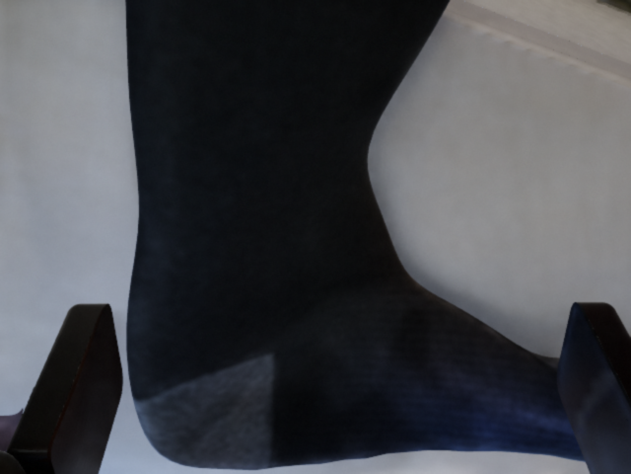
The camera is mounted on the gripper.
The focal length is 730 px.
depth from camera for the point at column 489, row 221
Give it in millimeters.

Approx. 225 mm

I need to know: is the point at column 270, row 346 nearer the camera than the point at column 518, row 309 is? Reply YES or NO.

YES

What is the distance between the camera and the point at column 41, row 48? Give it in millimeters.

Approx. 188 mm

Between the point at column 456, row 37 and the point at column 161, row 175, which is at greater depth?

The point at column 456, row 37

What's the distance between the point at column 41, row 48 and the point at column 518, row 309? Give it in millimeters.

Approx. 169 mm

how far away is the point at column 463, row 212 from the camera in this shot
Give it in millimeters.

Approx. 223 mm

